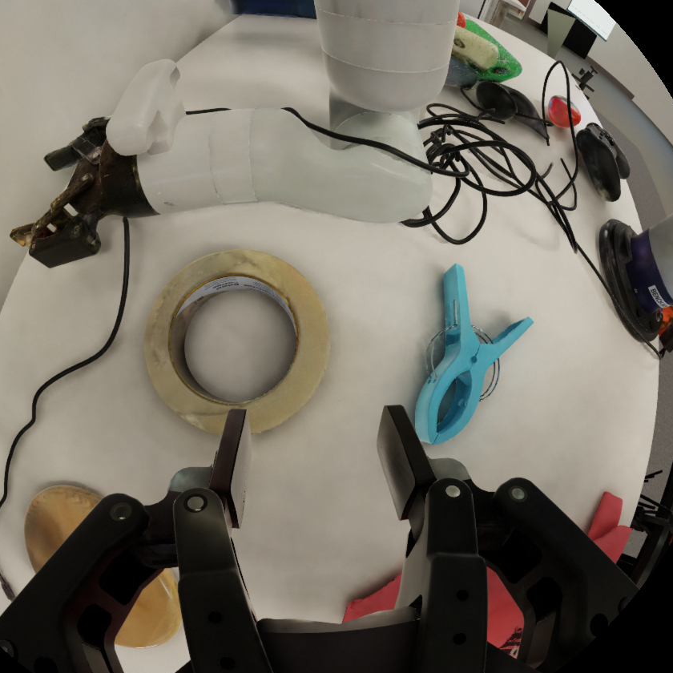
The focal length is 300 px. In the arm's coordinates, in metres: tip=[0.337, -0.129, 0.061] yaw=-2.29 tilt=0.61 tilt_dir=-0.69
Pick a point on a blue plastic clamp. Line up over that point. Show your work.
Blue plastic clamp: at (461, 354)
Going straight down, the gripper lands at: (309, 413)
Error right in the image ≈ 0.096 m
Error up in the image ≈ 0.033 m
Image right, in the arm's axes = (cos(yaw), sin(yaw)) = (cos(-2.29), sin(-2.29)) = (-0.659, -0.752)
Image up, in the arm's axes = (-sin(yaw), cos(yaw)) = (0.752, -0.659)
Move = error right × image right + error up × image up = 0.096 × (-0.659, -0.752) + 0.033 × (0.752, -0.659) = (-0.038, -0.094) m
Target = tip + move = (0.337, -0.129) + (-0.038, -0.094) = (0.299, -0.223) m
Length of the move = √((-0.038)² + (-0.094)²) = 0.101 m
Lined up already (within 0.02 m)? 0.101 ≥ 0.02, so no
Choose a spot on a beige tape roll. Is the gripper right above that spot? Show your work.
Beige tape roll: at (288, 395)
Going straight down, the gripper lands at: (309, 413)
Error right in the image ≈ -0.013 m
Error up in the image ≈ 0.011 m
Image right, in the arm's axes = (cos(yaw), sin(yaw)) = (cos(-2.29), sin(-2.29)) = (-0.659, -0.752)
Image up, in the arm's axes = (-sin(yaw), cos(yaw)) = (0.752, -0.659)
Move = error right × image right + error up × image up = -0.013 × (-0.659, -0.752) + 0.011 × (0.752, -0.659) = (0.017, 0.003) m
Target = tip + move = (0.337, -0.129) + (0.017, 0.003) = (0.354, -0.126) m
Length of the move = √(0.017² + 0.003²) = 0.017 m
Lined up (within 0.02 m)? 0.017 < 0.02, so yes
